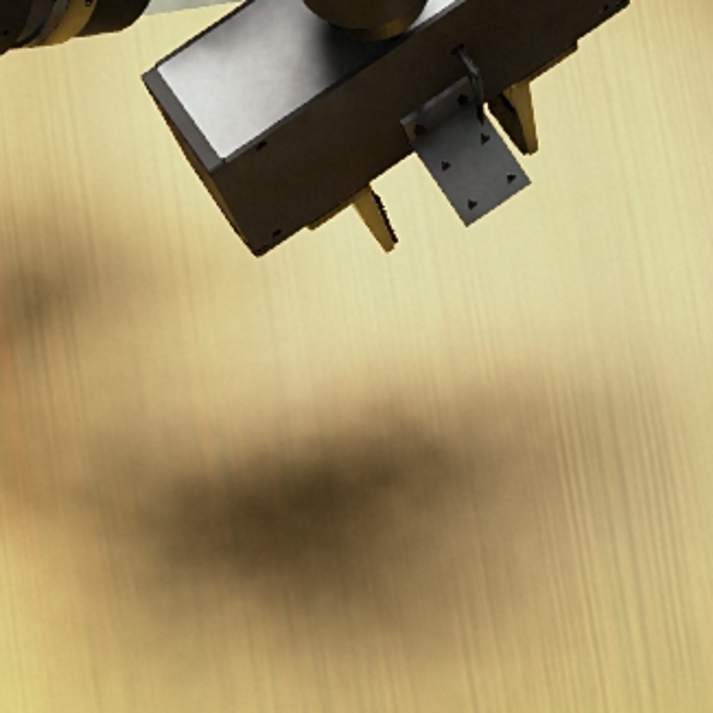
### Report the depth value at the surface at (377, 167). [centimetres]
114.9

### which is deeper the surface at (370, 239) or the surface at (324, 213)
surface at (370, 239)

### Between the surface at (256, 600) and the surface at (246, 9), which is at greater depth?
surface at (256, 600)

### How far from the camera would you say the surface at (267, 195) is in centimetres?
111.6

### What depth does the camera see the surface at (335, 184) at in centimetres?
114.0

